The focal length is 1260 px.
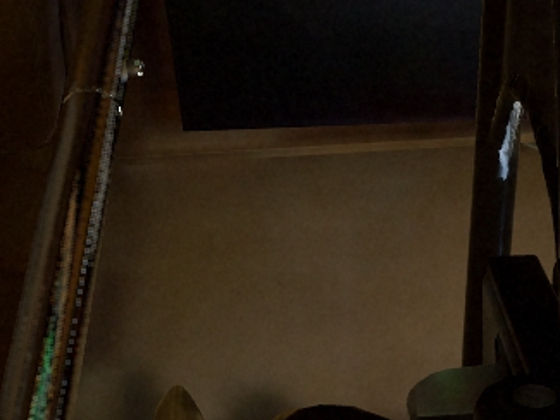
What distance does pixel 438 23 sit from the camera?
4.228 feet

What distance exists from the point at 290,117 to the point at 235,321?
422mm

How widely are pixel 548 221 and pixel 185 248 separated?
522 mm

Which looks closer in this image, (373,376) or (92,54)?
(92,54)

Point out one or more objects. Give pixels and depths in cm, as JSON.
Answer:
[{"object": "metallic clothes rack", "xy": [107, 12], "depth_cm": 57.0}]

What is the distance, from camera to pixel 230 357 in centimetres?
166.9

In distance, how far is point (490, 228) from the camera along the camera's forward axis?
19.2 centimetres

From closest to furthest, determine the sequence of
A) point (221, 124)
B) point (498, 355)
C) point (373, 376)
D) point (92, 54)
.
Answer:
1. point (498, 355)
2. point (92, 54)
3. point (221, 124)
4. point (373, 376)

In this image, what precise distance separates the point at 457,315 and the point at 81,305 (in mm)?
1273

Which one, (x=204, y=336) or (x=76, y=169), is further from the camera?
(x=204, y=336)

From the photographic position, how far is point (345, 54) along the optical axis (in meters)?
1.318

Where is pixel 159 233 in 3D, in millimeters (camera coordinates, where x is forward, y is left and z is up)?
(1844, 174, -33)

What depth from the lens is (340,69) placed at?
133.3 cm

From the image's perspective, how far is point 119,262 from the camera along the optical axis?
1.809 metres

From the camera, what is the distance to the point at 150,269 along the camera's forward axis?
5.886 ft

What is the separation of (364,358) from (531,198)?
381 millimetres

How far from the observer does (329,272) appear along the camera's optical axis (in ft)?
5.778

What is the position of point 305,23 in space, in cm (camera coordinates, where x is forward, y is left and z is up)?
(129.1, -2.6, 19.2)
